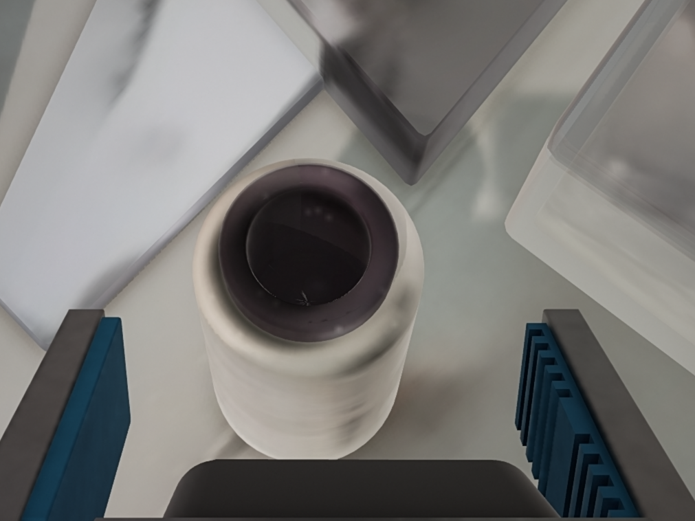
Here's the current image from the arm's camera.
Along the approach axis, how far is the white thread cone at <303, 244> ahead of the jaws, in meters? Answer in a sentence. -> Along the tool axis, the white thread cone at <303, 244> sits beyond the tool tip by 0.047 m.
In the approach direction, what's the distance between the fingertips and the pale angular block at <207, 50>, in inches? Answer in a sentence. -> The gripper's remaining advance to be level with the pale angular block at <207, 50> is 6.5 in.
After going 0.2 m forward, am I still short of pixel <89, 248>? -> no
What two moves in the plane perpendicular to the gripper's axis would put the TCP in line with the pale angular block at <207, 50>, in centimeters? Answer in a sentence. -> Aligning the claw with the pale angular block at <207, 50> in the end effector's frame takes 3.6 cm to the left and 1.3 cm up.
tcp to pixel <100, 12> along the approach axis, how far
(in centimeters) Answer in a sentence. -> The gripper's remaining advance to be level with pixel <100, 12> is 17.7 cm.
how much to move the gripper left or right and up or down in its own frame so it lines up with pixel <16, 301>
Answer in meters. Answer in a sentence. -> The in-plane displacement from the gripper axis to pixel <16, 301> amounts to 0.089 m to the left and 0.047 m down.
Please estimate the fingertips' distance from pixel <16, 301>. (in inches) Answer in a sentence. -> From the end effector fingertips to pixel <16, 301> it is 5.7 in.
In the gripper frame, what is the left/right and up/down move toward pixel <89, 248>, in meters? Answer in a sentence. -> To line the gripper up with pixel <89, 248> in its own frame, it should move 0.069 m to the left and 0.036 m down.
